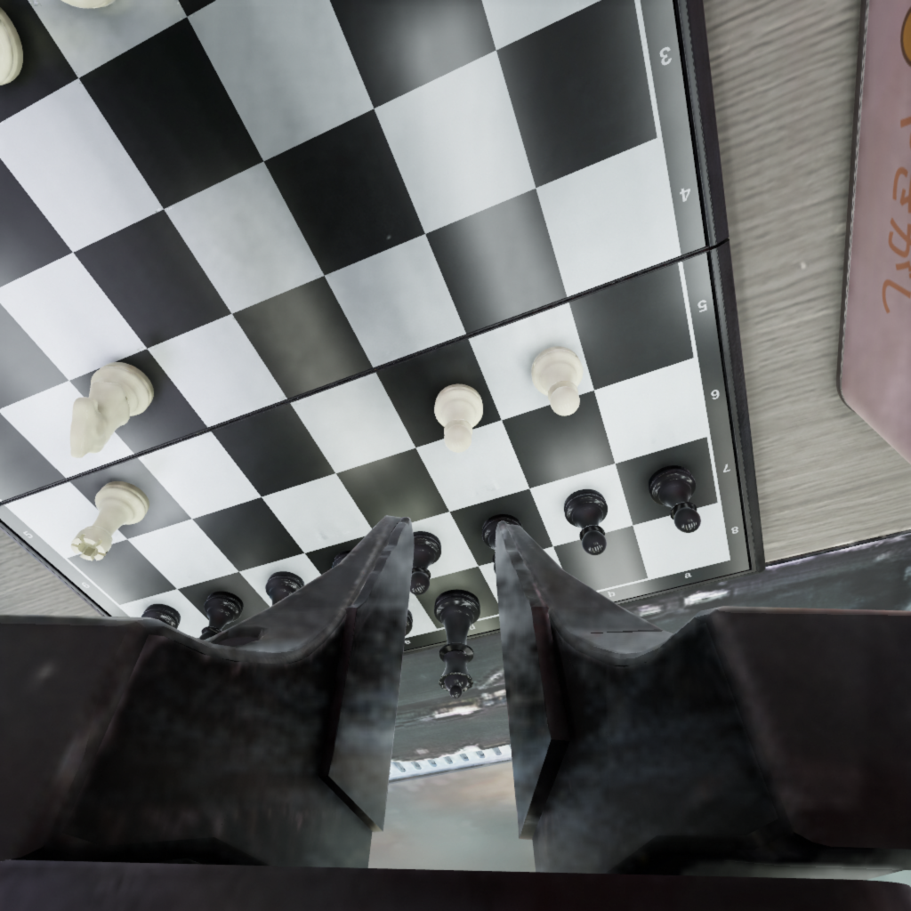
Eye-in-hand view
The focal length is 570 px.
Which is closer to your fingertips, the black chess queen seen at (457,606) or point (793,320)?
the black chess queen
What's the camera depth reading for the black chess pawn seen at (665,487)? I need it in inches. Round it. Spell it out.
eight inches
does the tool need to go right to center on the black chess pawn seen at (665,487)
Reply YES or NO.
YES
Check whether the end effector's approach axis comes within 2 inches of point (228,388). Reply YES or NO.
NO
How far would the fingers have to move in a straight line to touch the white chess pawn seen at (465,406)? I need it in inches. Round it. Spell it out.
two inches
